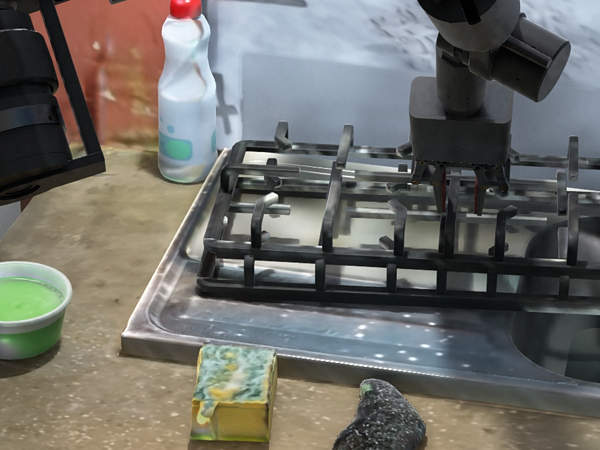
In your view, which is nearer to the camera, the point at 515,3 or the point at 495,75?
the point at 515,3

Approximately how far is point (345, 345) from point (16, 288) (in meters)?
0.337

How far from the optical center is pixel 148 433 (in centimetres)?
190.2

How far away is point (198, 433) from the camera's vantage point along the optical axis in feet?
6.195

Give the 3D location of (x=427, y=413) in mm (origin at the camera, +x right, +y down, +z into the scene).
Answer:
(121, 179, 1936)

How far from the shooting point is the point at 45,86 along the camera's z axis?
1415mm

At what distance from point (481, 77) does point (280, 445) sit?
0.393m

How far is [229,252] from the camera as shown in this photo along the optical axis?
207.1 cm

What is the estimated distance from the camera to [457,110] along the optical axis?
187.9 cm

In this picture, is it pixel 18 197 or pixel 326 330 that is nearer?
pixel 18 197

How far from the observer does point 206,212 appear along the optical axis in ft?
7.323

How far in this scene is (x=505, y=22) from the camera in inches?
63.58

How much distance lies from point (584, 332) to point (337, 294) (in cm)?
33.1

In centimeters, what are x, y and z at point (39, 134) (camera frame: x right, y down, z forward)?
(-17.6, -6.1, 138.9)

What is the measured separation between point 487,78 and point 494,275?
331 millimetres

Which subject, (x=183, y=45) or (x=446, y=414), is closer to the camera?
(x=446, y=414)

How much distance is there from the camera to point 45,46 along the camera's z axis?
142.3 cm
